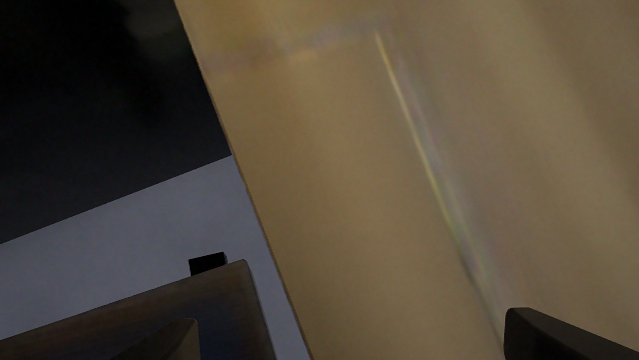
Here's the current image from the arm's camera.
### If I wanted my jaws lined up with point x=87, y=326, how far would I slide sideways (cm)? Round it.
I'd say 7 cm left.

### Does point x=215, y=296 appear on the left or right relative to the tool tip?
Confirmed: left.

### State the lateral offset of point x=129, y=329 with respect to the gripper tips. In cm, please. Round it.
Around 6 cm left.

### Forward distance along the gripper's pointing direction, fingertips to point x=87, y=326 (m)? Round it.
Estimated 0.05 m.

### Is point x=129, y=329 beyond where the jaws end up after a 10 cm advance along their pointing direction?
No

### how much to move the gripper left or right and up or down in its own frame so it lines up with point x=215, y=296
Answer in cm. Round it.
You'd move 4 cm left and 2 cm down.

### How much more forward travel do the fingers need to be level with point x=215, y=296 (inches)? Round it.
I'd say 2 in.

